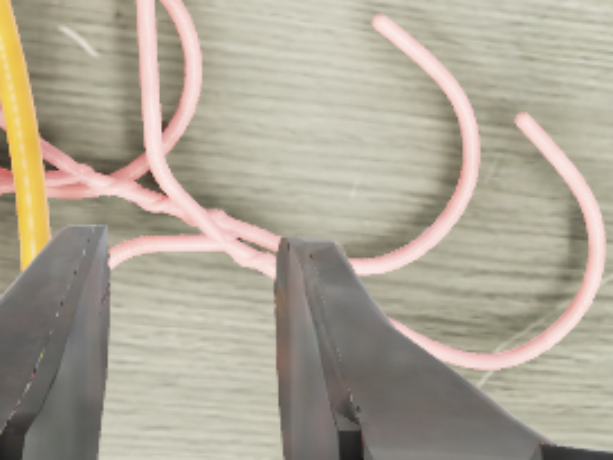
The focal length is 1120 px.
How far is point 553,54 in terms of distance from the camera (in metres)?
0.266

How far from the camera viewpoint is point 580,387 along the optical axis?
0.960ft

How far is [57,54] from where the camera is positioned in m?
0.236

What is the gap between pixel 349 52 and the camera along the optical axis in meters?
0.253

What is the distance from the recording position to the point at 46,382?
0.301 feet

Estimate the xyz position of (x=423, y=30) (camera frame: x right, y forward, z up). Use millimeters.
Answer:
(27, 256, 46)

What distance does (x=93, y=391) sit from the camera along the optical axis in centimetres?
13.0

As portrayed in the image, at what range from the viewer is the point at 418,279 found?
0.273 m

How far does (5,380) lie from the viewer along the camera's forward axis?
92 mm
